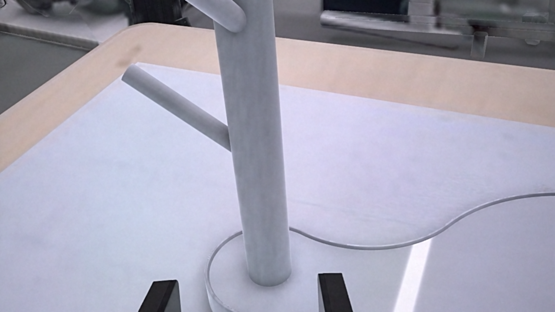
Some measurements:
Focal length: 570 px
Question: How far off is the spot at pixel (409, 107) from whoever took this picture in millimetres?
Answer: 389 mm

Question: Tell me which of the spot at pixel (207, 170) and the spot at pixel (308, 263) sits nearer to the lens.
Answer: the spot at pixel (308, 263)

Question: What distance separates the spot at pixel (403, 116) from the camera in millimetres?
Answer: 381 mm

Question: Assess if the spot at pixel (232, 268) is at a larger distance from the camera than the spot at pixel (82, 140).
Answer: nope

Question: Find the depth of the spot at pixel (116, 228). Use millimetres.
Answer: 307 mm

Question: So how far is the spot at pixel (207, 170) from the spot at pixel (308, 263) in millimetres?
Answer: 111 mm

